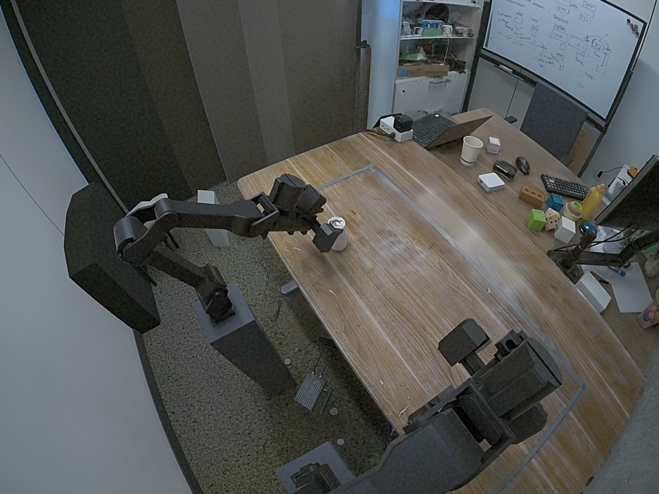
1. i need the depth for the black keyboard at (562,190)
1) 108.4cm
2) 231.2cm
3) 493.3cm
1
2. i need the depth for the black laptop at (441,127)
1) 135.2cm
2) 283.3cm
1
3. i need the depth for the spot at pixel (534,202)
1) 62.1cm
2) 104.8cm
2
4. i need the depth for the orange brown brick at (537,197)
1) 103.5cm
2) 197.6cm
1
5. i need the depth for the yellow mustard bottle at (587,209)
1) 45.8cm
2) 97.4cm
3) 207.0cm
2
